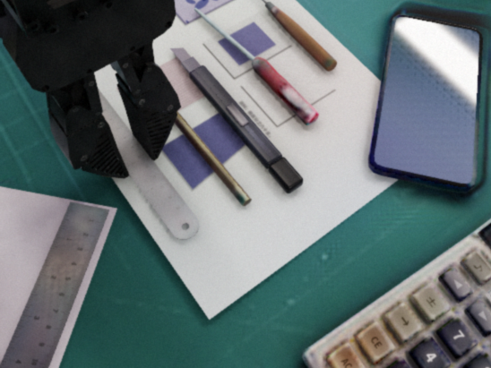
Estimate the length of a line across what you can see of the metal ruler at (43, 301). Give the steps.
Real size ≈ 2.8 cm
Opposite edges: (29, 296), (69, 311)
Size in the image = √((69 - 29)² + (311 - 296)²) = 43 px
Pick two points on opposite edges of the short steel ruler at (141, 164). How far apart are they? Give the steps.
Real size ≈ 1.9 cm
Opposite edges: (129, 174), (151, 158)
Size in the image = √((151 - 129)² + (174 - 158)²) = 27 px
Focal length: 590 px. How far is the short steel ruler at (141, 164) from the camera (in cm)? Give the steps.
Distance from the camera = focal length · real size / size in the image = 590 · 1.9 / 27 = 41.5 cm
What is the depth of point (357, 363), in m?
0.335
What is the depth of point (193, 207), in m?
0.399
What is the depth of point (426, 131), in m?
0.432
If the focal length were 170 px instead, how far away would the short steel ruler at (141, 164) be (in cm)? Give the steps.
Distance from the camera = focal length · real size / size in the image = 170 · 1.9 / 27 = 12.0 cm
